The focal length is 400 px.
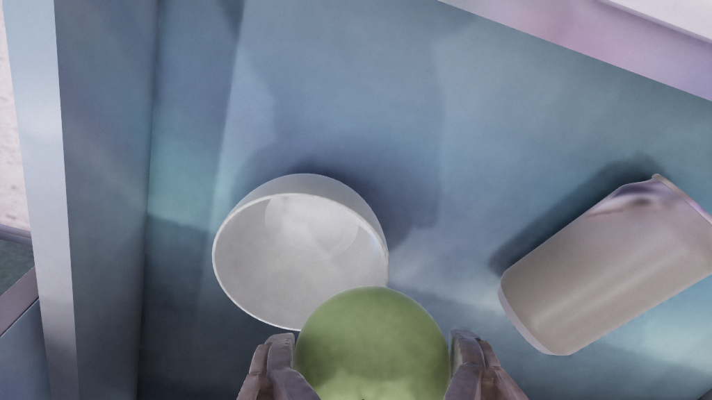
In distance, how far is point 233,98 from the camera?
0.241 meters

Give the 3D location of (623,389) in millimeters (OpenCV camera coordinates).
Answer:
(247, 175, 369)

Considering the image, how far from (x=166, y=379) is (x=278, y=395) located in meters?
0.310

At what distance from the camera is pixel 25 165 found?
0.572 feet

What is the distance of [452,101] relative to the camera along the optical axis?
0.780ft

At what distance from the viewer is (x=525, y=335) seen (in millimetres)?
256

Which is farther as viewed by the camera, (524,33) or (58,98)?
(524,33)

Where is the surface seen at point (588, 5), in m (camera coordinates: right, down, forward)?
(0.079, -0.066, 0.136)

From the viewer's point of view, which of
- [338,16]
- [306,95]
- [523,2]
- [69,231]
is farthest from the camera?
[306,95]

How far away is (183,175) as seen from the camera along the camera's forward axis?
0.882 ft

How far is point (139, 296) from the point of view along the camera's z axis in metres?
0.320

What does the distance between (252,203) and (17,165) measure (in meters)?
1.126

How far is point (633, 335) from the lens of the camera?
1.093 feet

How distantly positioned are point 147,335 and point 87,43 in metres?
0.271

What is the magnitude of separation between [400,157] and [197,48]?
13.6 cm

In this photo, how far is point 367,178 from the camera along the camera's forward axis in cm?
26.6

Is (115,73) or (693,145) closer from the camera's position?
(115,73)
